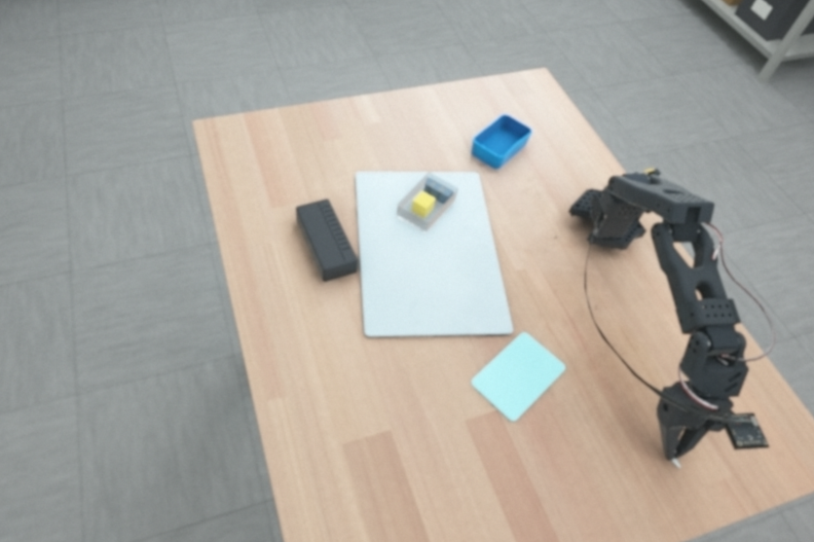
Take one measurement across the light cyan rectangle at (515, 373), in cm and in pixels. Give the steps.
Actual span ≈ 7.0 cm
Opposite edges: (497, 355), (539, 395)
Span in pixels = √((539 - 497)² + (395 - 355)²) = 58 px
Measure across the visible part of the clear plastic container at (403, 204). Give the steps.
Actual span ≈ 6.2 cm
Opposite edges: (411, 188), (442, 215)
Span in pixels = √((442 - 411)² + (215 - 188)²) = 41 px
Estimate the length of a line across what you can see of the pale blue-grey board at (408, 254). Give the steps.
Actual span ≈ 19.5 cm
Opposite edges: (360, 257), (494, 249)
Span in pixels = √((494 - 360)² + (257 - 249)²) = 134 px
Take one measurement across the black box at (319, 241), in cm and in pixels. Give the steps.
Actual span ≈ 5.7 cm
Opposite edges: (307, 247), (344, 231)
Span in pixels = √((344 - 307)² + (247 - 231)²) = 40 px
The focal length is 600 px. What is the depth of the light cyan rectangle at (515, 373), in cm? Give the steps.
Distance = focal length · actual span / span in pixels = 600 · 7.0 / 58 = 72.4 cm
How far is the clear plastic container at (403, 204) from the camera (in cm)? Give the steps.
Distance = focal length · actual span / span in pixels = 600 · 6.2 / 41 = 90.7 cm
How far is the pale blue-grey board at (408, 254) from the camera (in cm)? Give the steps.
Distance = focal length · actual span / span in pixels = 600 · 19.5 / 134 = 87.3 cm
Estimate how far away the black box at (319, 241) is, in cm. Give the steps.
Distance = focal length · actual span / span in pixels = 600 · 5.7 / 40 = 85.5 cm
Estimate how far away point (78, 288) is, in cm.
165.5
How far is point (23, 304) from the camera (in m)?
1.614
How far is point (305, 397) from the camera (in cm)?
72.0
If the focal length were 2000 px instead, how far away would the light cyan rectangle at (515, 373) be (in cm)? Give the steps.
Distance = focal length · actual span / span in pixels = 2000 · 7.0 / 58 = 241.4 cm
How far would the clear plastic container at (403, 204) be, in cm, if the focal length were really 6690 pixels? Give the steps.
Distance = focal length · actual span / span in pixels = 6690 · 6.2 / 41 = 1011.7 cm
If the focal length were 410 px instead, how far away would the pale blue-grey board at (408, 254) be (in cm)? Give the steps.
Distance = focal length · actual span / span in pixels = 410 · 19.5 / 134 = 59.7 cm
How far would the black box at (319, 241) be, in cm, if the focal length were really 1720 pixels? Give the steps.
Distance = focal length · actual span / span in pixels = 1720 · 5.7 / 40 = 245.1 cm
